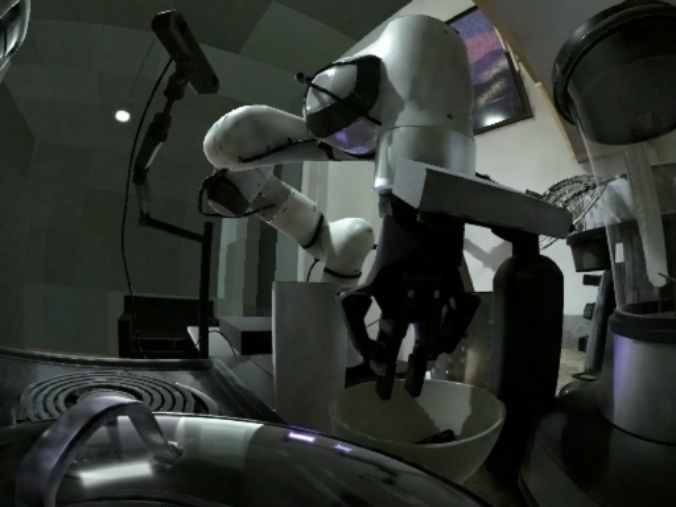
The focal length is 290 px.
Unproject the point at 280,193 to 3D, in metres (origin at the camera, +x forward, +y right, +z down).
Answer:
(0.683, -0.137, -0.143)

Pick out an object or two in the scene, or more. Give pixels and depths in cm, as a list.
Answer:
- black round kitchenware (573,107): 14.5 cm
- silver round strainer (549,192): 28.5 cm

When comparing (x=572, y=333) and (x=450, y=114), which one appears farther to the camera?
(x=572, y=333)

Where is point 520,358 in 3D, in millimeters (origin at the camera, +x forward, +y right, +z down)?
(210, 158, 91)

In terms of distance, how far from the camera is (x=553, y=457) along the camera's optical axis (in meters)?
0.13

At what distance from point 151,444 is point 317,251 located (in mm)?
721

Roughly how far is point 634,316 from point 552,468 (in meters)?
0.12

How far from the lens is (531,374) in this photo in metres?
0.20

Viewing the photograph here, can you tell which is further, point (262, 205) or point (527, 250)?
point (262, 205)

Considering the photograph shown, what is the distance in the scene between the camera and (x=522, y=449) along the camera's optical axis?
0.637ft

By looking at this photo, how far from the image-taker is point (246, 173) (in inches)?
21.95

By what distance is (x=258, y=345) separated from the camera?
97.9 cm

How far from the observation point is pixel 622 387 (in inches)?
3.73

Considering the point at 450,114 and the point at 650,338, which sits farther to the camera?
the point at 450,114

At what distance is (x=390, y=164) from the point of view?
0.21m

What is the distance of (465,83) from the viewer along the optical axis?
19.7 cm

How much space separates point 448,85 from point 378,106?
6.1 centimetres

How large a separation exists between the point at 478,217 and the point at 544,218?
0.191 ft
